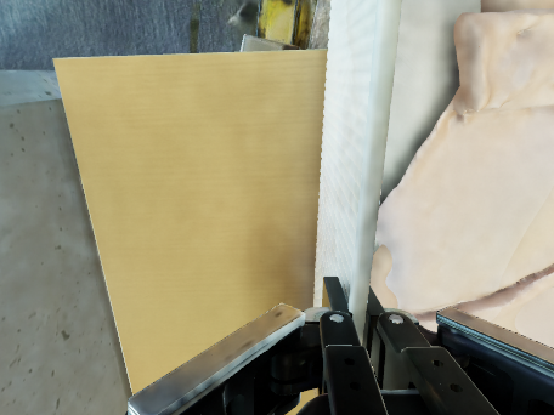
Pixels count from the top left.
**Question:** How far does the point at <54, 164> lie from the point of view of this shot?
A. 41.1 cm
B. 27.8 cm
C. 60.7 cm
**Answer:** B.

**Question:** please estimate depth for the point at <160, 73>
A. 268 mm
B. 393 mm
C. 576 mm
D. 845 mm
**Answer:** A.

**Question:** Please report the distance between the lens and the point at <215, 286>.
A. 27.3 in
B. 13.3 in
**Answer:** B.

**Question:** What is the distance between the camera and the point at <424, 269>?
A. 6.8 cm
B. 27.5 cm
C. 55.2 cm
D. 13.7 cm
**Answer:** B.

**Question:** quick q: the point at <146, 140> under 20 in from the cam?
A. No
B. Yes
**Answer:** B.

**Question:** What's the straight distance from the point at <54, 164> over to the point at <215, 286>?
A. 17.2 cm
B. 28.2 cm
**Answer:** A.

